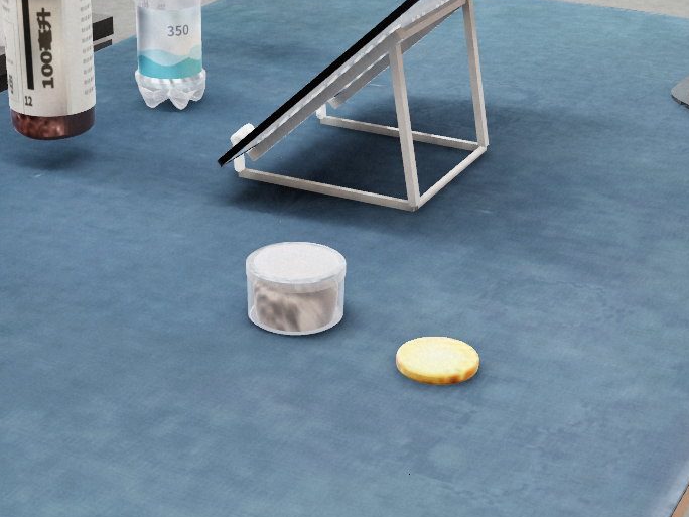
What's the distance to the yellow round lid @ 427,352 from the camera position (mm)? Tell me briefly.
Maybe 874 mm.
Tell me how far into the scene the small clear jar @ 288,312 sits, measured from the camera. Use mm. Answer in a sentence.
Its depth is about 899 mm.
What's the straight distance from the yellow round lid @ 427,352 over to the easel @ 417,26 (mm)? Tell me briefly.
approx 306 mm
Does the gap between the lens and the easel @ 417,26 exceed 600 mm? (yes/no)
Yes
How far apart are the small clear jar @ 288,312 and the spot at 435,298 in real space, point to point (mm)? Tell me briefly.
Around 110 mm.
The clear water bottle @ 161,3 to the spot at 596,98, how far (mm)? Tell me briefly.
Looks like 399 mm.
does the clear water bottle @ 161,3 exceed 2000 mm in distance from the camera
(yes/no)
No
